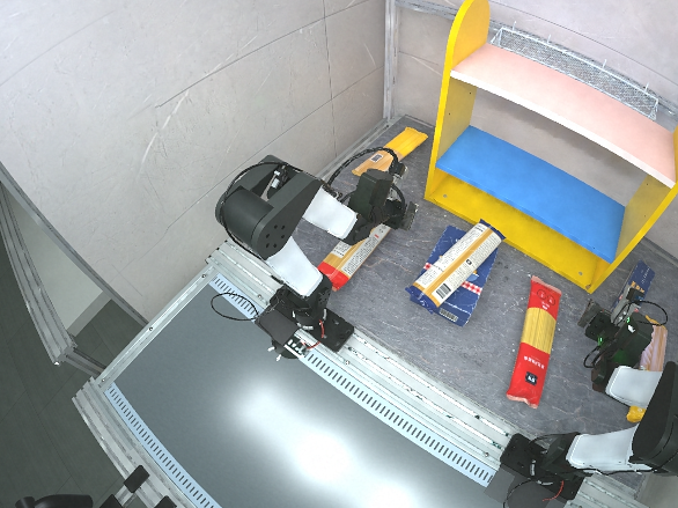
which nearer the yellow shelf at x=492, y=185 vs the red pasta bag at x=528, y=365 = The red pasta bag.
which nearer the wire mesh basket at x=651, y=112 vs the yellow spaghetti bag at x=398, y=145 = The wire mesh basket.
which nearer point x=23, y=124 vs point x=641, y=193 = Point x=23, y=124.
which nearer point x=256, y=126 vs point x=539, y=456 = Point x=539, y=456.
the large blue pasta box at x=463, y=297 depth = 73.8 centimeters.
